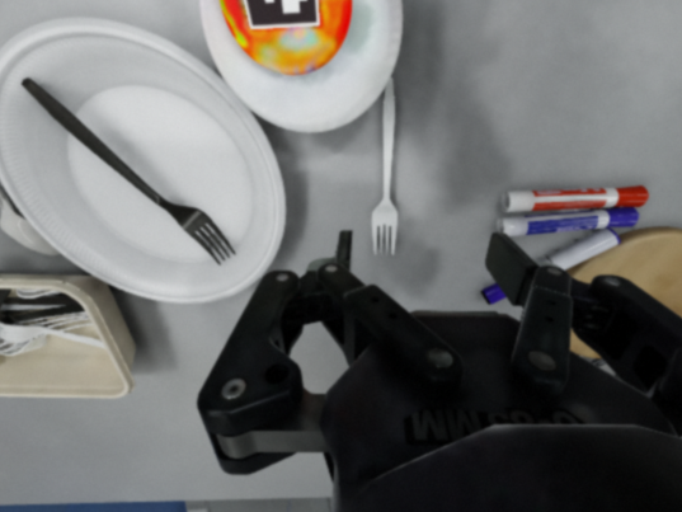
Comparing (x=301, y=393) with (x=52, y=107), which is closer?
(x=301, y=393)

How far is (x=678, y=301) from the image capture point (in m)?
0.279

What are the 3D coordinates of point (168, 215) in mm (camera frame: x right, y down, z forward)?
(-157, -38, 282)

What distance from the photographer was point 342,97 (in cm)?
16.4

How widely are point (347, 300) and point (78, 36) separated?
0.806ft

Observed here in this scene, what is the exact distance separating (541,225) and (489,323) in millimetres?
208

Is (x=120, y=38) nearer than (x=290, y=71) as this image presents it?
No

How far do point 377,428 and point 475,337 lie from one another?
41 millimetres

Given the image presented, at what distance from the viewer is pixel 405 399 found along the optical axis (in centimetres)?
7.0

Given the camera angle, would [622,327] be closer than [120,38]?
Yes

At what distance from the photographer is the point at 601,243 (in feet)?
0.819

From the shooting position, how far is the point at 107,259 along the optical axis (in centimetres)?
29.1

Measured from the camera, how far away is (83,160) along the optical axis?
0.261 meters

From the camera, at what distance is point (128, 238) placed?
0.297 metres

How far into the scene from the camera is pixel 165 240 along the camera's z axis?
0.969 ft

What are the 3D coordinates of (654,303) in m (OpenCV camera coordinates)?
(0.107, 0.016, 0.092)

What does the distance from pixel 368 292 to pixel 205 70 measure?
19.3cm
